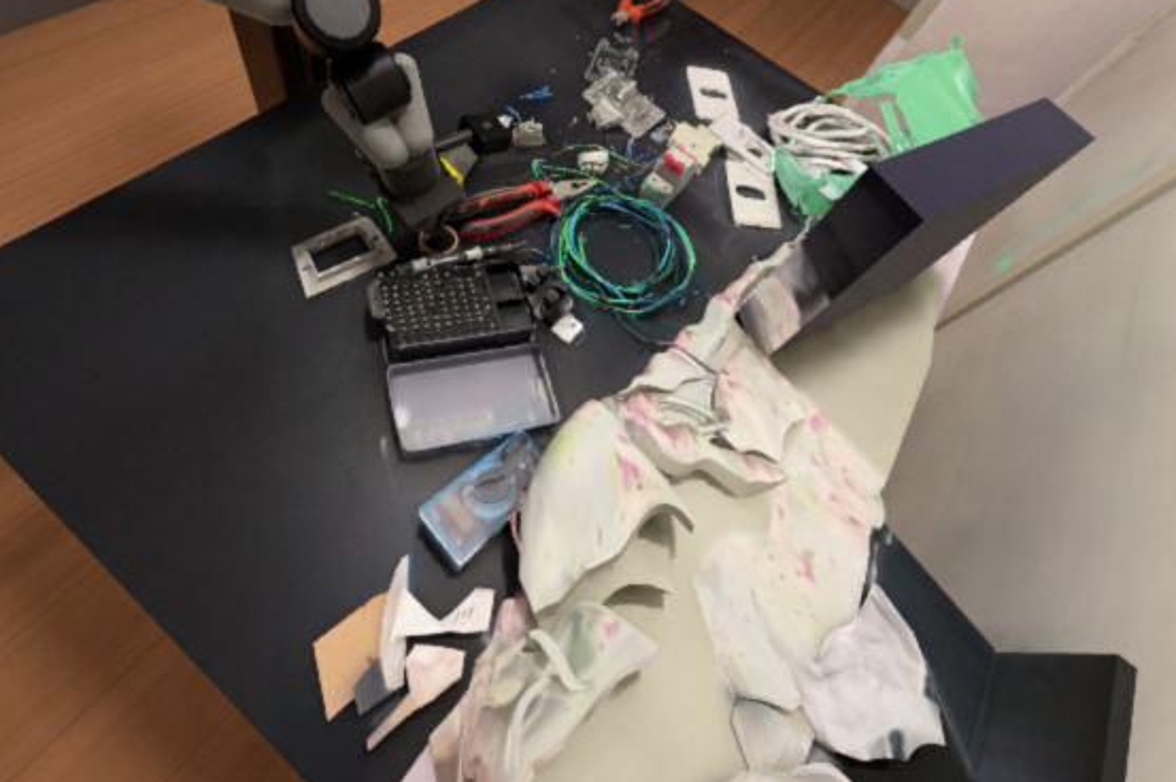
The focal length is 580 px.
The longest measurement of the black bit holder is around 15.0 centimetres.
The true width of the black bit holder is 9.3 centimetres.
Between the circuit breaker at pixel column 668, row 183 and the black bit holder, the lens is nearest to the black bit holder.
